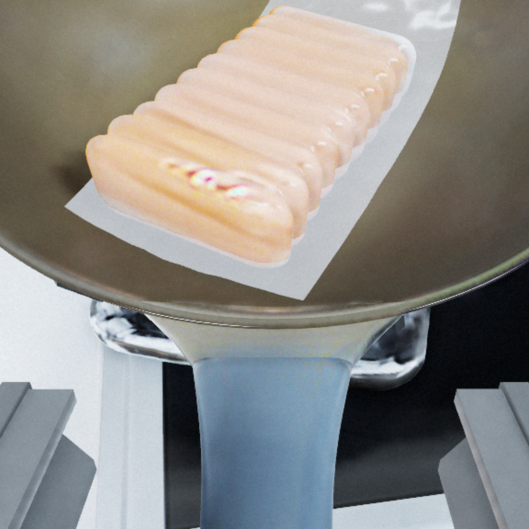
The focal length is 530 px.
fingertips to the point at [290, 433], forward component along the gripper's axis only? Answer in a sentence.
The fingertips would draw level with the point at [290, 433] after a forward move of 3.8 cm.
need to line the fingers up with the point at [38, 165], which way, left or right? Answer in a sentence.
Compared with the jaws, the point at [38, 165] is off to the left.
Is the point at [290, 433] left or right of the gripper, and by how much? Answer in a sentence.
The off-center distance of the point at [290, 433] from the gripper centerline is 0.5 cm right.
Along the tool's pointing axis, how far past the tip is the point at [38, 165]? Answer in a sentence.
In the gripper's forward direction, the gap from the tips to the point at [38, 165] measures 19.6 cm.
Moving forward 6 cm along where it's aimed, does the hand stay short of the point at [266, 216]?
yes
